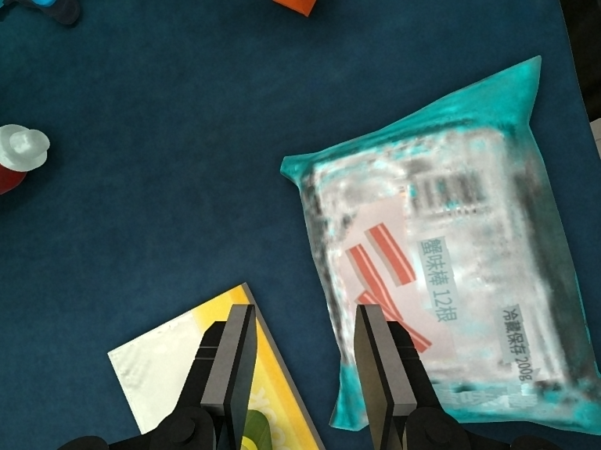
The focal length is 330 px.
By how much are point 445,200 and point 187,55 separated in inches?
9.45

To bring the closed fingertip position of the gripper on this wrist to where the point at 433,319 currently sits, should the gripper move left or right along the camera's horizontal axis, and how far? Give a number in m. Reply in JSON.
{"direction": "right", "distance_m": 0.075}

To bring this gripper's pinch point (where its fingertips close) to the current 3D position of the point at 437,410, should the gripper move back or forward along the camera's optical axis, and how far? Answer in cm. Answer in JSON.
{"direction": "back", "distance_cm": 3.5}

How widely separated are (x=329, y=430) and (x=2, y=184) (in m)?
0.36

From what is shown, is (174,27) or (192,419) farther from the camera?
(174,27)

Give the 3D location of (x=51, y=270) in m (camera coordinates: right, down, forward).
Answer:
(-0.245, 0.045, 0.323)

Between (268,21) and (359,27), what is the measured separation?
0.07 metres

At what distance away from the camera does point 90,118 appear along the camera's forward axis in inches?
12.09

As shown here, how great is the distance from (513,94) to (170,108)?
10.16 inches

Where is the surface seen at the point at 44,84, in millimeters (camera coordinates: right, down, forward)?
(-249, -137, 320)

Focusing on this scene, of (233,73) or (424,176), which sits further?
(233,73)

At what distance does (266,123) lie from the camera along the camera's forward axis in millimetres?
264

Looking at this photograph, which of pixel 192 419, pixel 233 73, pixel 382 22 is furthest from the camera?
pixel 233 73

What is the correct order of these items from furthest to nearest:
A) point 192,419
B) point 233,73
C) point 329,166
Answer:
point 233,73, point 329,166, point 192,419

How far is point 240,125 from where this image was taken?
26.9 cm

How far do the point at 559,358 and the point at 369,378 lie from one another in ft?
0.56

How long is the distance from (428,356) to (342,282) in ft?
0.22

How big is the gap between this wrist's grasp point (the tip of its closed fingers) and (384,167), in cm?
13.0

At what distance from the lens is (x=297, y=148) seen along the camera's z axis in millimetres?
258

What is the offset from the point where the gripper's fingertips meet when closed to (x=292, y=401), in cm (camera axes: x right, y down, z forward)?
(-0.8, 9.9, 14.7)

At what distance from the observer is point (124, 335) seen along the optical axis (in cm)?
30.3

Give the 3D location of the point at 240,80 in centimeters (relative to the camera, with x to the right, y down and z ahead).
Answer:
(-4.9, -11.8, 26.9)

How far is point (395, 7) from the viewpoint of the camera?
23.7cm

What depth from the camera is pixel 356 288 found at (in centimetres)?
20.5

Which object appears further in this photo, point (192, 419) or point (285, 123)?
point (285, 123)

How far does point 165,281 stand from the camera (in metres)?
0.29

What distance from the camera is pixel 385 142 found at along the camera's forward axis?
210mm
